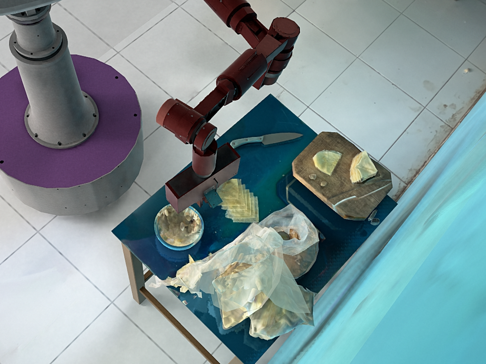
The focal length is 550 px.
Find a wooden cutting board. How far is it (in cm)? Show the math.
Pixel: (359, 195)
Edges: (307, 146), (378, 204)
Apparent span = √((378 - 307)² + (204 - 146)²) = 92 px
True span ≈ 24.1 cm
Distance from the camera = focal length × true span / apparent span = 550 × 24.1 / 92 = 144.1 cm
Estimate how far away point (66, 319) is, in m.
1.967
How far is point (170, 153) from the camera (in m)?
2.302
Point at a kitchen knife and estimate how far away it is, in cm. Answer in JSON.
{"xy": [235, 142], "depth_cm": 148.2}
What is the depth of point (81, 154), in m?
1.898
